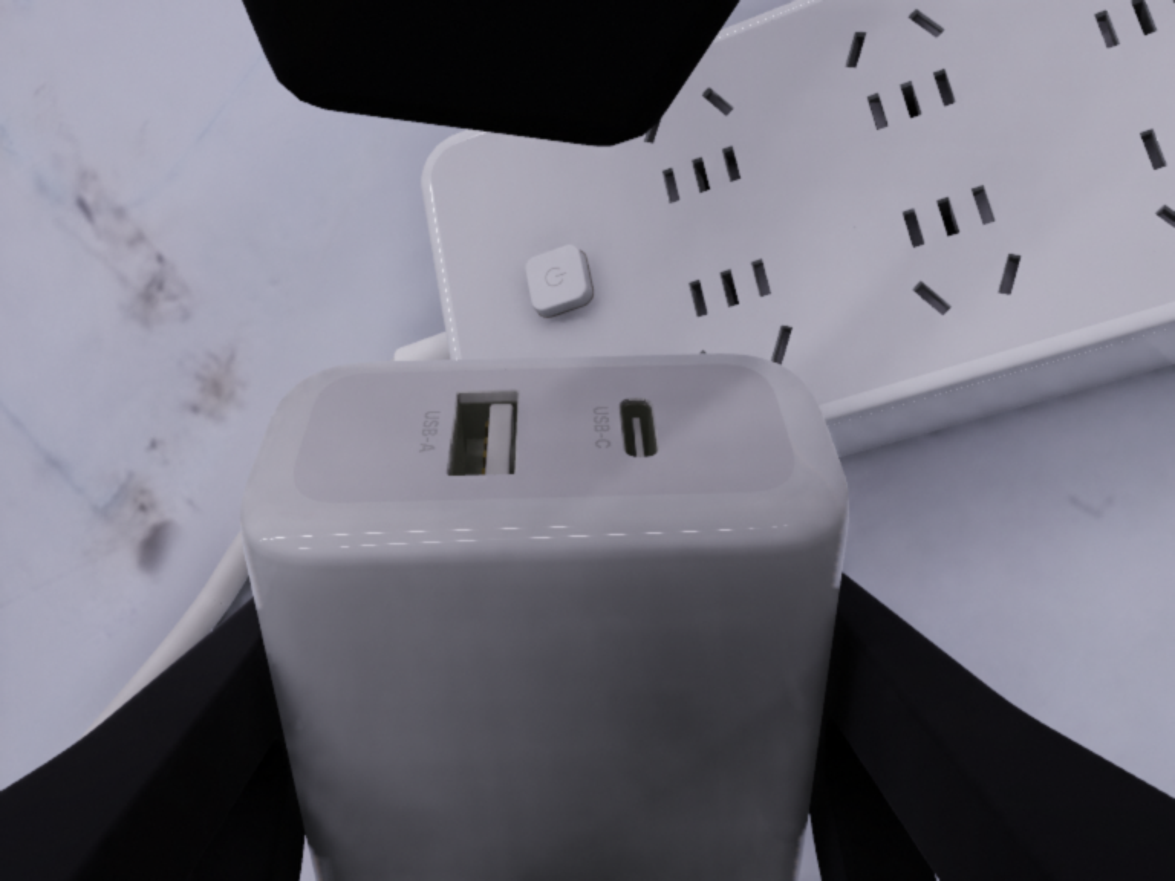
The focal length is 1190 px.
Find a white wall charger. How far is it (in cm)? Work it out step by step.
Position in the image: (540, 692)
Endpoints: (258, 617), (834, 617)
Span in pixels = 834 - 258 = 576 px
True span ~ 4.4 cm
Distance = focal length * true span / span in pixels = 1190 * 4.4 / 576 = 9.1 cm
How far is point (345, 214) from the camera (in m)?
0.302
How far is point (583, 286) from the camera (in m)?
0.236
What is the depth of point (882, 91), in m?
0.227
